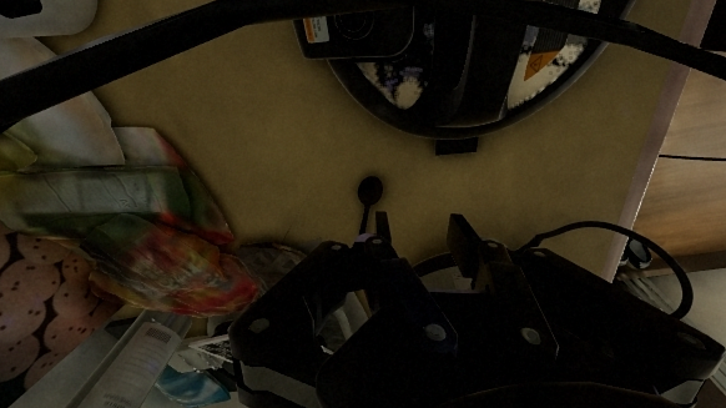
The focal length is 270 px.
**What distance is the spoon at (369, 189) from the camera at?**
331 millimetres

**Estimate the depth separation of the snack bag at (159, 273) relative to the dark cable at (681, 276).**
95 millimetres

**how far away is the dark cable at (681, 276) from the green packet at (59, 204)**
666 millimetres

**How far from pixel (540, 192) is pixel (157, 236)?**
480 millimetres

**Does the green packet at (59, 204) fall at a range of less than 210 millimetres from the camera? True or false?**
false

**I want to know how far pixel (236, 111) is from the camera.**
288 millimetres

